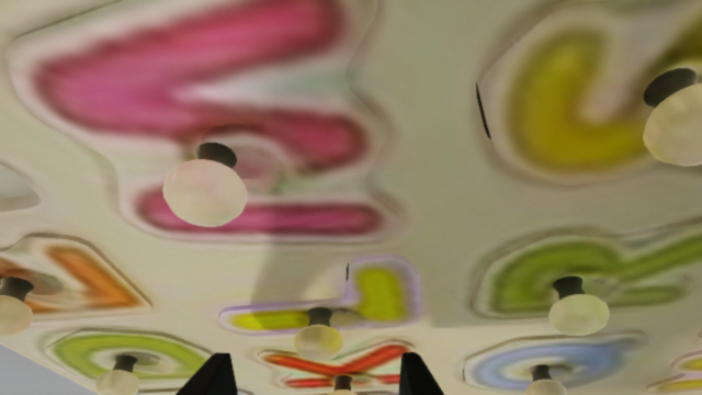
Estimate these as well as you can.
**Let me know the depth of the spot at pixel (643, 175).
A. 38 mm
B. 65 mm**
B.

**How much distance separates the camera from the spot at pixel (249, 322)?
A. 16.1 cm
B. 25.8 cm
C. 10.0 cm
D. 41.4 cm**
C.

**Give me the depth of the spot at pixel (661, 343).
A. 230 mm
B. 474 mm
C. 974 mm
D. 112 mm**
D.

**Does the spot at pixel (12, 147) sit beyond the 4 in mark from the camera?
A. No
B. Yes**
A.

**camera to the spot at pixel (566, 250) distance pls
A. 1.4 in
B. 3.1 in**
B.

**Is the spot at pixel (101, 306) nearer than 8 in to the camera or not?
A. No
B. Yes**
B.

